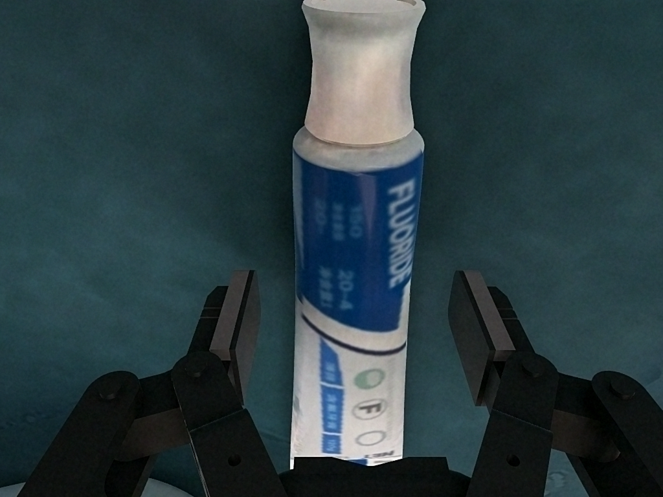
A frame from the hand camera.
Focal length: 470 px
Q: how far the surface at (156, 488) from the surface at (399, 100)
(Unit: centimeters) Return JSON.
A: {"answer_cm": 22.9}
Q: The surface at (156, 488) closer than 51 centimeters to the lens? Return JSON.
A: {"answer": true}
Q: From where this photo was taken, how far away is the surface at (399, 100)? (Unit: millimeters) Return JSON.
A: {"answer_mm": 113}
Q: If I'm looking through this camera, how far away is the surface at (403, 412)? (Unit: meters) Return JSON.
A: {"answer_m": 0.198}
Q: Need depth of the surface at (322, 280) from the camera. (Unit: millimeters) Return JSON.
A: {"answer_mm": 138}
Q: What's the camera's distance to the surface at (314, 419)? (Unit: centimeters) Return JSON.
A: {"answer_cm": 18.6}
